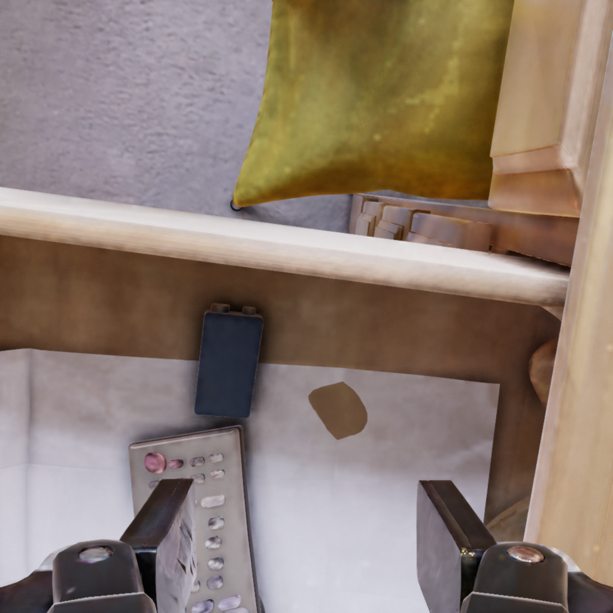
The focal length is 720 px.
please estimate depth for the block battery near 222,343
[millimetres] Somewhere near 310 millimeters.
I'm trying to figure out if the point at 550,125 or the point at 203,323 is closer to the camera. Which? The point at 550,125.
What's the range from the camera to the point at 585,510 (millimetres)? Looks like 176 millimeters.
